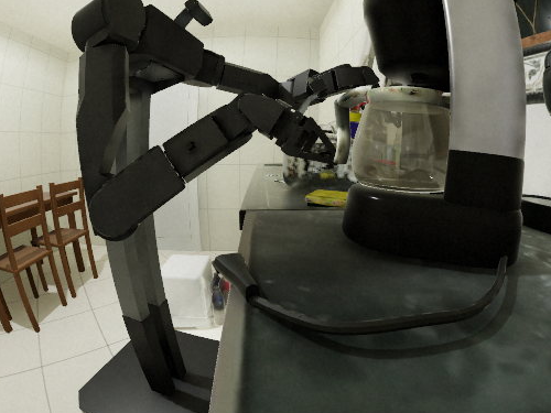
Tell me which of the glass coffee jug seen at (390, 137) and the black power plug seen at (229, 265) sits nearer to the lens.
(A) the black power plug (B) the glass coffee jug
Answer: A
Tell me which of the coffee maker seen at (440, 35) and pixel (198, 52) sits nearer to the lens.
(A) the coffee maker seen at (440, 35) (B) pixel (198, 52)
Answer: A
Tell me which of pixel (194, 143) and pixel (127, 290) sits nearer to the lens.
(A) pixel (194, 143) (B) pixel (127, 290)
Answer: A
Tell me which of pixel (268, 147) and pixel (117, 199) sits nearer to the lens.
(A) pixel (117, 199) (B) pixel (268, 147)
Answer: A
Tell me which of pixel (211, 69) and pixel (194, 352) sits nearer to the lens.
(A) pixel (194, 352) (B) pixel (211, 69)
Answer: B
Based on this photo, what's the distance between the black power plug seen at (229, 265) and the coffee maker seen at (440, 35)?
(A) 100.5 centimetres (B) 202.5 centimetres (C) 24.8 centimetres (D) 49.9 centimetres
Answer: C
